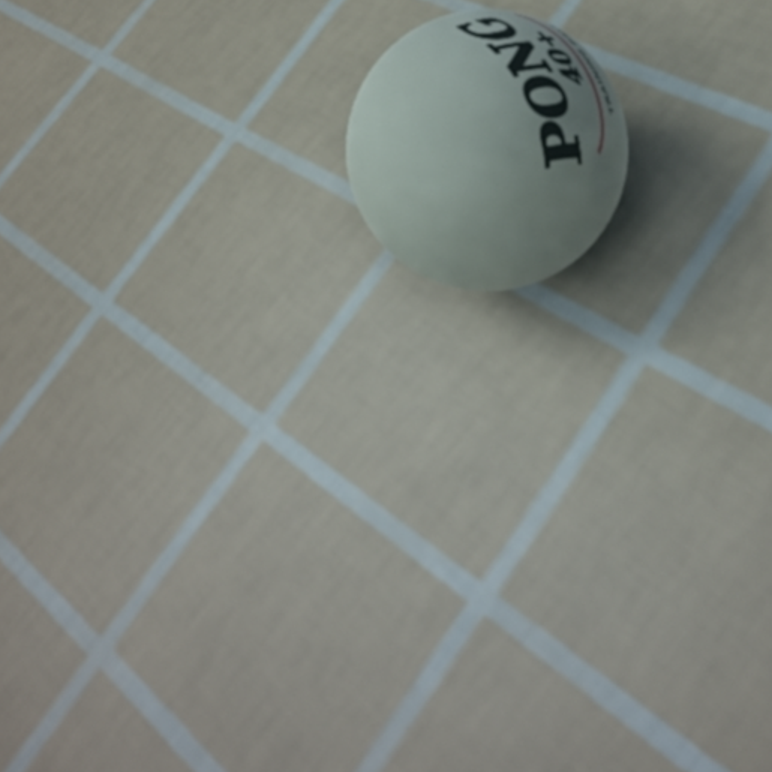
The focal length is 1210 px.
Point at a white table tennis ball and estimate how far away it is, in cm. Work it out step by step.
Location: (471, 126)
Opposite edges: (346, 149), (627, 149)
Apparent span = 627 - 346 = 281 px
True span ~ 3.8 cm
Depth = focal length * true span / apparent span = 1210 * 3.8 / 281 = 16.4 cm
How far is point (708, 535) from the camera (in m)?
0.154
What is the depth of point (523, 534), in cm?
16.4
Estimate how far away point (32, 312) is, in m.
0.224
